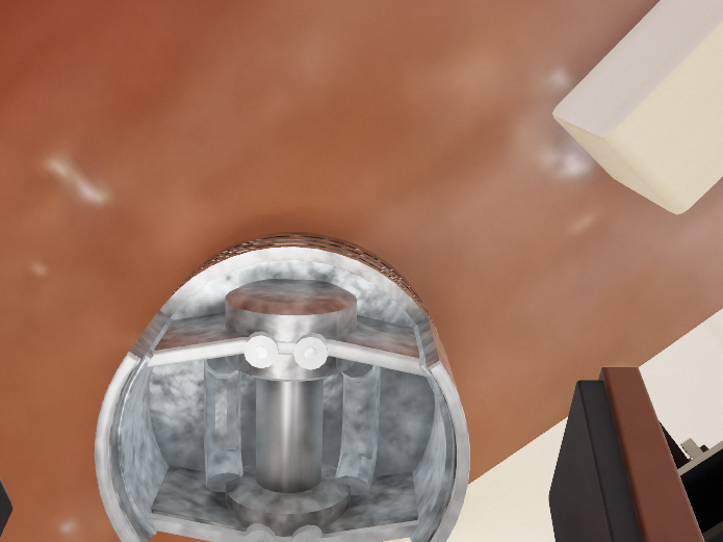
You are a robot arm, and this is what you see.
Okay, the light wooden wire brush at (664,95) versus the silver metal piston at (336,386): which one's closer to the camera?
Answer:
the light wooden wire brush
Distance from camera to the spot at (98,437) minus distance to the spot at (682,535): what is it?
Answer:
~30 millimeters
Looking at this photo, is the spot at (705,463) or the spot at (217,530) farther from where the picture was taken?
Answer:
the spot at (705,463)
